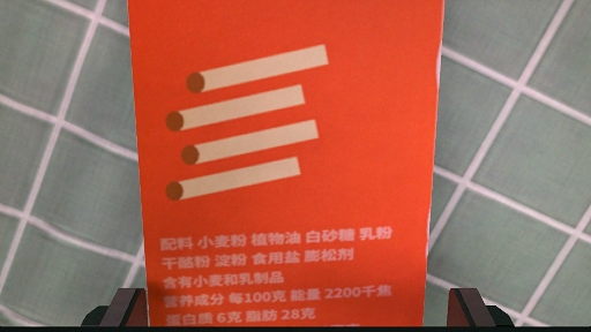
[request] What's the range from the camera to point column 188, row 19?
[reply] Roughly 18.6cm from the viewpoint.
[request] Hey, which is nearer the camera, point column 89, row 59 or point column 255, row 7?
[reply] Looks like point column 255, row 7.
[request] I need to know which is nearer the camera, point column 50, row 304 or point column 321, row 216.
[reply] Point column 321, row 216 is closest.
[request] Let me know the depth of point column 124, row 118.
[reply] 24.4cm, roughly.
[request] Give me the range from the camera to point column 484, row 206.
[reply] Estimated at 25.6cm.
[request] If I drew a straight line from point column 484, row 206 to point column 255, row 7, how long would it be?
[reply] Just about 11.9cm.
